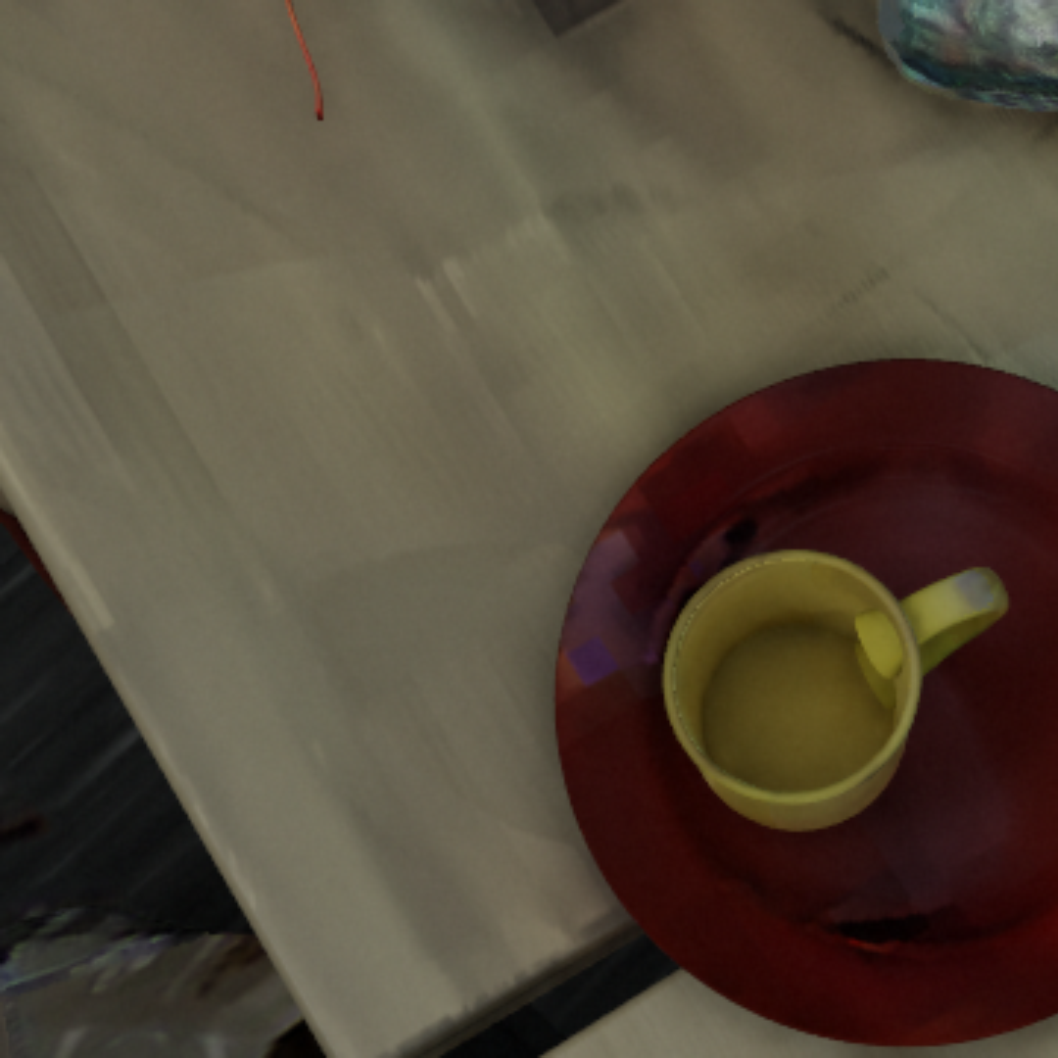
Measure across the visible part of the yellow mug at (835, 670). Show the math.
Physical size ~ 8.8 cm
Endpoints: (705, 582), (911, 722)
Size in pixels = sqrt((911 - 705)**2 + (722 - 582)**2) = 249 px
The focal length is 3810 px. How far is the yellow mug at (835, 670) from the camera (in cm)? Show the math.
Distance from the camera = focal length * physical size / size in pixels = 3810 * 8.8 / 249 = 134.7 cm
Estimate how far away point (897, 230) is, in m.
1.480
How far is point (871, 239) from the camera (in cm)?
148.0
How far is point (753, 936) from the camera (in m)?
1.398
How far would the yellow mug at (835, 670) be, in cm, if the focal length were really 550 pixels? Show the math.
Distance from the camera = focal length * physical size / size in pixels = 550 * 8.8 / 249 = 19.4 cm
